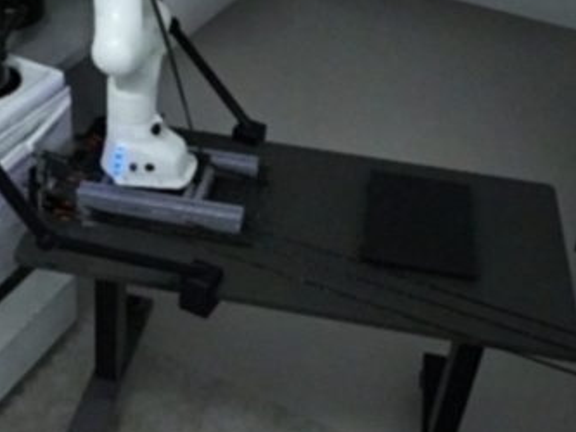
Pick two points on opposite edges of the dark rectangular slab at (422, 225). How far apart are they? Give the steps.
True span ~ 25.0 cm
Opposite edges: (363, 216), (473, 233)
Span in the image = sqrt((473 - 363)**2 + (233 - 216)**2) = 111 px
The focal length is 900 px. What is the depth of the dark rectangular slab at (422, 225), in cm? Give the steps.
Distance from the camera = focal length * true span / span in the image = 900 * 25.0 / 111 = 202.7 cm
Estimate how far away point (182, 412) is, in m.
2.544
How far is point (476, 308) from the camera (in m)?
1.877
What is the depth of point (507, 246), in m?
2.052
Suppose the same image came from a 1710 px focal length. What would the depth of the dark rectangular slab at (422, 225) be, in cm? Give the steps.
Distance from the camera = focal length * true span / span in the image = 1710 * 25.0 / 111 = 385.1 cm
